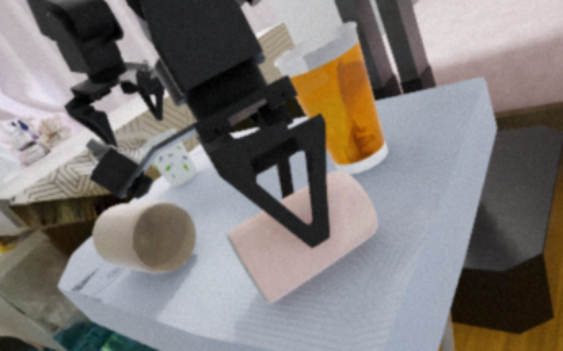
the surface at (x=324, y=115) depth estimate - 37.7 centimetres
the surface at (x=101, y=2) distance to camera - 55.5 centimetres
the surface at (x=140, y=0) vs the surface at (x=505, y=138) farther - The surface at (x=505, y=138)
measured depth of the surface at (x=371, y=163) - 40.0 centimetres
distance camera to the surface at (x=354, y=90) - 36.5 centimetres
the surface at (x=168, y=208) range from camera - 42.8 centimetres
